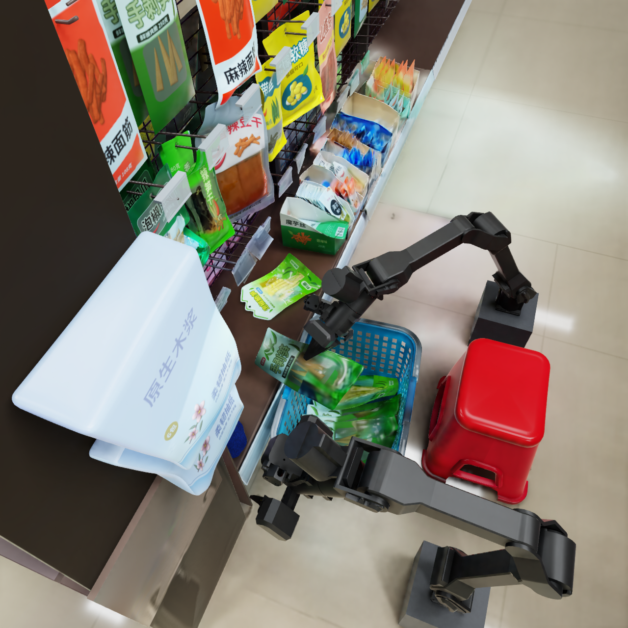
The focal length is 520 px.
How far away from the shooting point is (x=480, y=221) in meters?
1.10

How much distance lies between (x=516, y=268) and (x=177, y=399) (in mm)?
972

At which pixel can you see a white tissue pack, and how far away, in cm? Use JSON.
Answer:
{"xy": [161, 337], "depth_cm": 47.3}

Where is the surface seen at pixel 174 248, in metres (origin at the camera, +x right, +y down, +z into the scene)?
(-0.138, -0.064, 0.517)

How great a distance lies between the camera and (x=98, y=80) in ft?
2.15

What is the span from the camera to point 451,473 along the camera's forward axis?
124.3cm

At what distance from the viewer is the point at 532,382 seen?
3.804ft

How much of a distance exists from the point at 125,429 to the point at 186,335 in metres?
0.12

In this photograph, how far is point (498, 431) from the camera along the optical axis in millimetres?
1091

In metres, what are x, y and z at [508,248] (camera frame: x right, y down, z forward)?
(0.430, -0.146, 1.156)

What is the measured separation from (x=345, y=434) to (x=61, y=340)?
0.92m

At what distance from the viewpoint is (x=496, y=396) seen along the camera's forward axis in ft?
3.75

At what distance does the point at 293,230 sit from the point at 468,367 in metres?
0.63

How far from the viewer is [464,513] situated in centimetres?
65.6

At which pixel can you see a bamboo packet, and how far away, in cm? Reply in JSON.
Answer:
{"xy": [275, 358], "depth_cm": 116.3}

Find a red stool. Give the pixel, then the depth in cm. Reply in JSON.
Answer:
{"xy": [472, 430], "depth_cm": 111.2}

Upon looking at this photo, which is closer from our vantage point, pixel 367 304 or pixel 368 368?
pixel 367 304

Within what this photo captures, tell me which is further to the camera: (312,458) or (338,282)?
(338,282)

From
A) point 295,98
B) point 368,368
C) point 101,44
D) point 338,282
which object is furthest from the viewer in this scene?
point 368,368

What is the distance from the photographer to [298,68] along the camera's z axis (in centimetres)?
124.3

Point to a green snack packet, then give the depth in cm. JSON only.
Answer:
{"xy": [286, 280], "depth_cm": 146.9}
